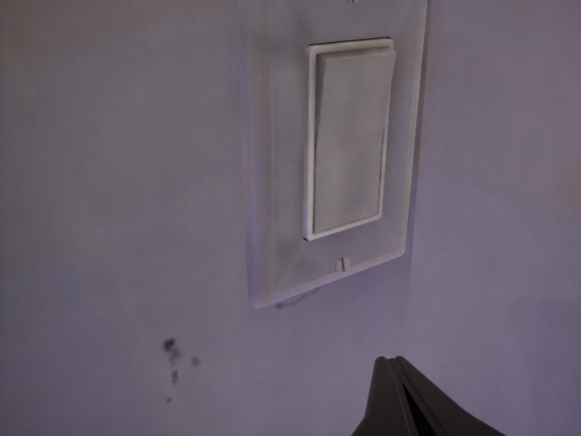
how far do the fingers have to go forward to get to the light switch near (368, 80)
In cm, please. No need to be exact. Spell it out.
nine centimetres
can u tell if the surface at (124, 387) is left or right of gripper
left
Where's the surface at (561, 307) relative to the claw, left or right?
right
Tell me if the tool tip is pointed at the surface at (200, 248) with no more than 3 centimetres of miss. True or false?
false
